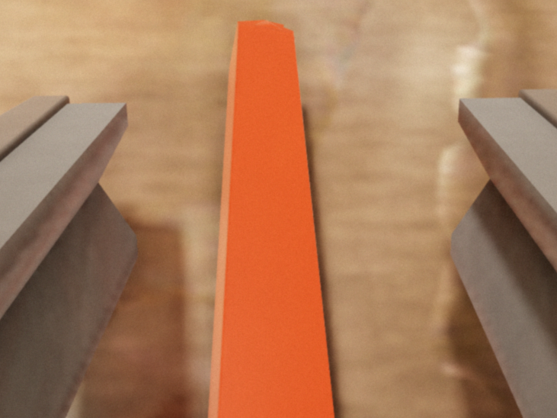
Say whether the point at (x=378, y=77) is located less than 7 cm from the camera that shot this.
No.
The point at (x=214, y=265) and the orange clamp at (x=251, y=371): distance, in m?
0.031 m.
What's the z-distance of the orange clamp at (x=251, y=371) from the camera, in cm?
10.7 cm.
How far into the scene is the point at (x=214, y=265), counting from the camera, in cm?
13.5 cm.
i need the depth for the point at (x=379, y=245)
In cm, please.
14.0 cm.
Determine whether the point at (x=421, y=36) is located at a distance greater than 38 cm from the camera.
No.
